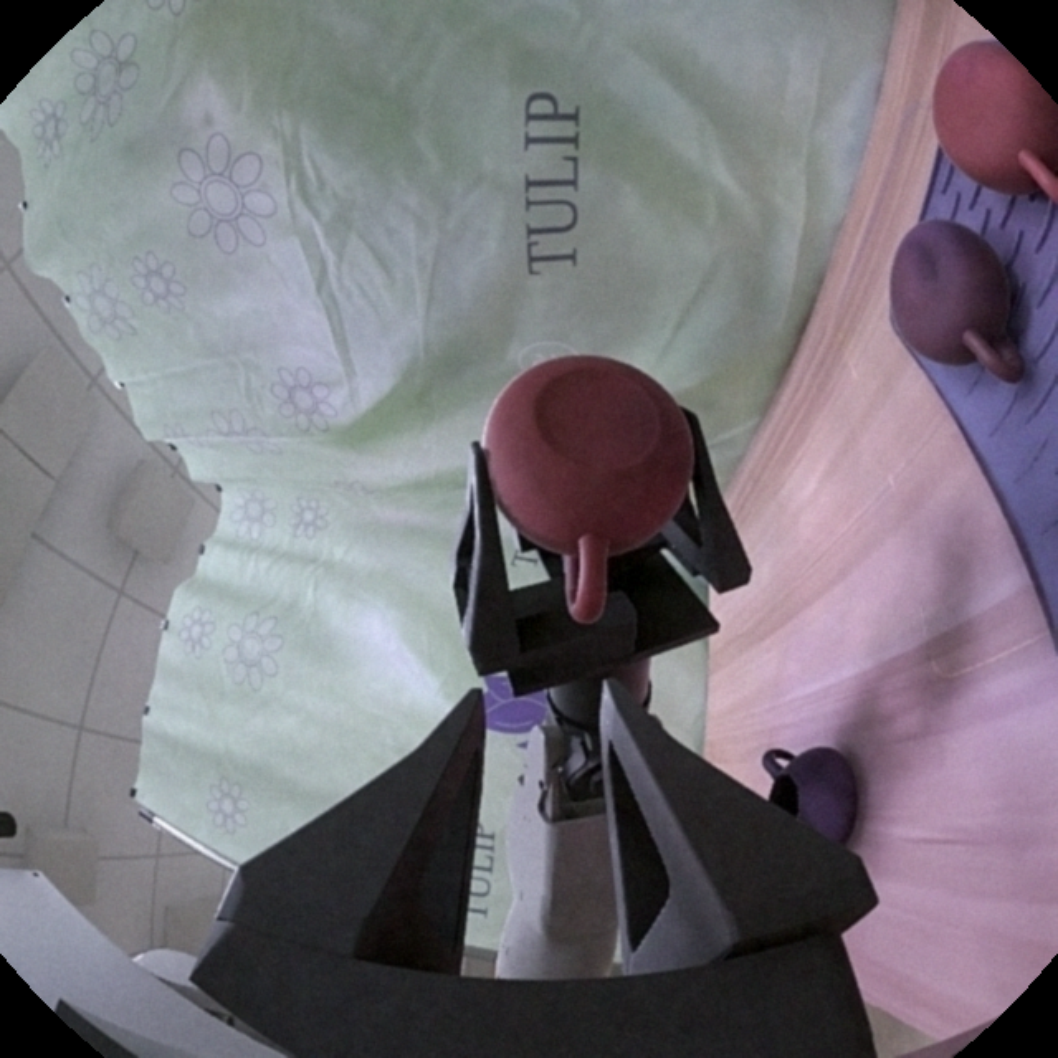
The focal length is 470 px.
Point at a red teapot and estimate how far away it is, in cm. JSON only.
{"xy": [569, 417], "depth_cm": 15.7}
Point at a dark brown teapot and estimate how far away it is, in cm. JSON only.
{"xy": [953, 314], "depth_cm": 13.7}
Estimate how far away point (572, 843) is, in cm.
24.9
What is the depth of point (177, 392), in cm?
61.3
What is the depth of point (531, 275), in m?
0.406
